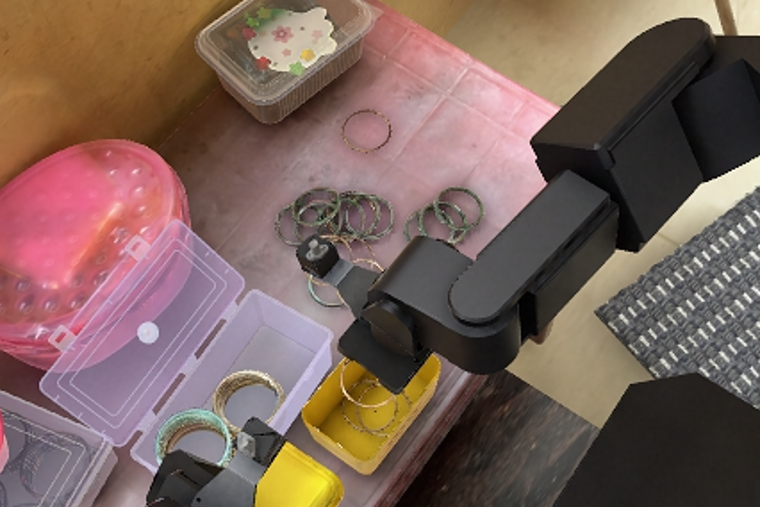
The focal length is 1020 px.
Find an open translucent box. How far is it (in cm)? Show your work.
Position in the image: (111, 395)
Opposite edges: (123, 445), (244, 279)
Apparent size = √((244 − 123)² + (445 − 279)²) = 205 px
Actual size ≈ 19.6 cm
Distance = focal length × actual size ÷ apparent size = 1020 × 19.6 ÷ 205 = 97.5 cm
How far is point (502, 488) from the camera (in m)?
1.46
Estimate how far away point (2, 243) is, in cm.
95.2
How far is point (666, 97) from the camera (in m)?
0.76
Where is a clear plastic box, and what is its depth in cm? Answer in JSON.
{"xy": [286, 99], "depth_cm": 112.5}
